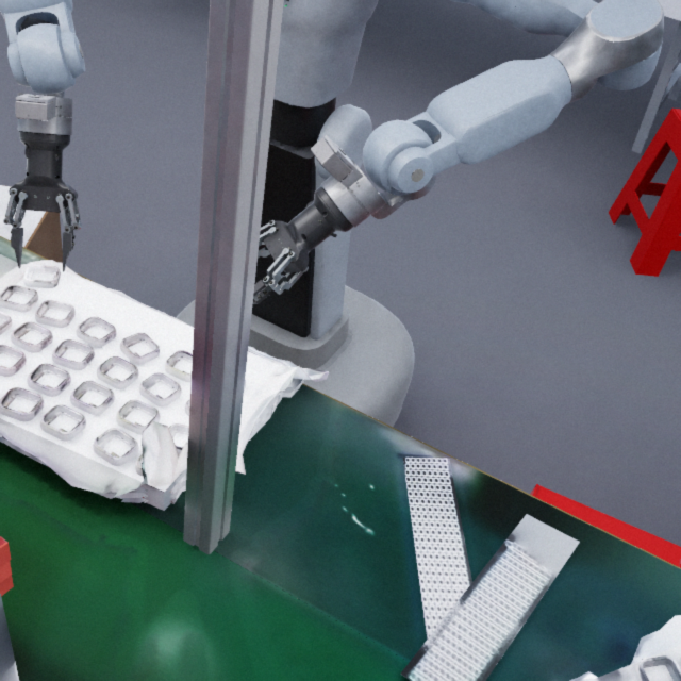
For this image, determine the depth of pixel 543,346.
2.66 m

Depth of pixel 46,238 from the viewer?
1.84 m

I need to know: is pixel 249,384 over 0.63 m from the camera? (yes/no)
Yes

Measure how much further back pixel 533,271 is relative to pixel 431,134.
1.72 m

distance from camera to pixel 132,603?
1.01 m

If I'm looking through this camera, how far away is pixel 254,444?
1.22 m

